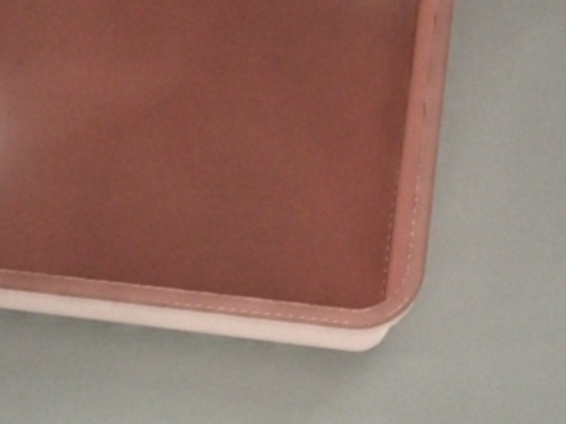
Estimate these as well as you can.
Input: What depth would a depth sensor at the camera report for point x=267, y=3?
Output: Around 28.7 cm
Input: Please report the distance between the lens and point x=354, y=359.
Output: Around 25.9 cm
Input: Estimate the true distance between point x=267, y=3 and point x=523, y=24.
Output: Around 7.5 cm
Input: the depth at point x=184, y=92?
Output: Around 28.3 cm
